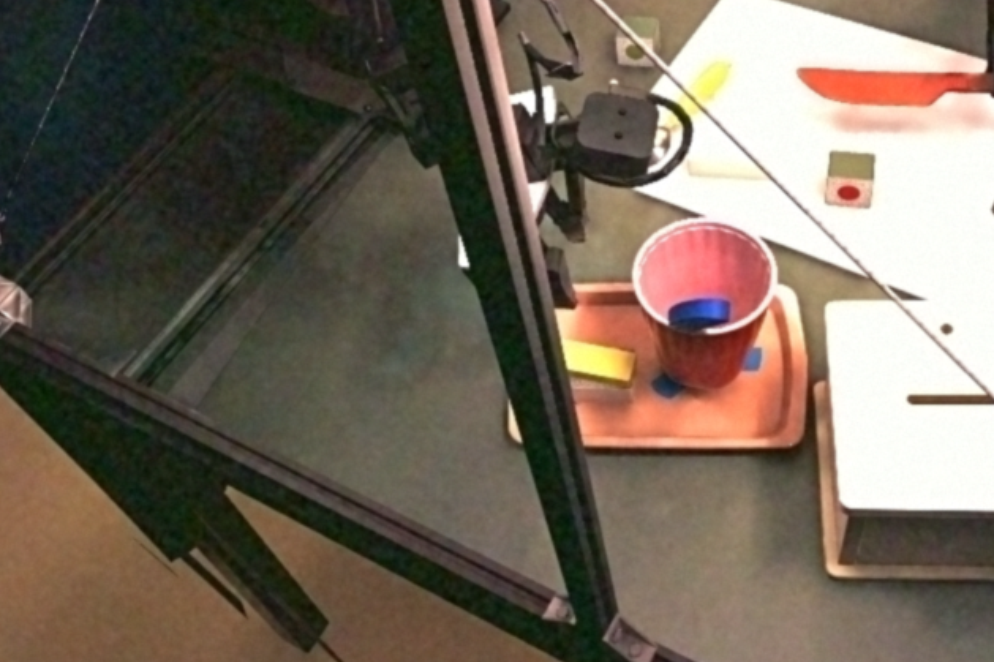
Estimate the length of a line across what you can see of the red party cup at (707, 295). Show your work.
Physical size ≈ 12.7 cm
Edges: (693, 218), (725, 386)
Size in pixels = √((725 − 693)² + (386 − 218)²) = 171 px
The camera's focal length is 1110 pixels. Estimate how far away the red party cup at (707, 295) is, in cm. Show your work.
Distance = focal length × physical size / size in pixels = 1110 × 12.7 / 171 = 82.4 cm
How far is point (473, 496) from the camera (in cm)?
80.9
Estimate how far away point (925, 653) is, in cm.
71.0
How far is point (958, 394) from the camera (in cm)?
69.5
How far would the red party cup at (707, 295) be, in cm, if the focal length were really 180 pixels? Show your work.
Distance = focal length × physical size / size in pixels = 180 × 12.7 / 171 = 13.4 cm
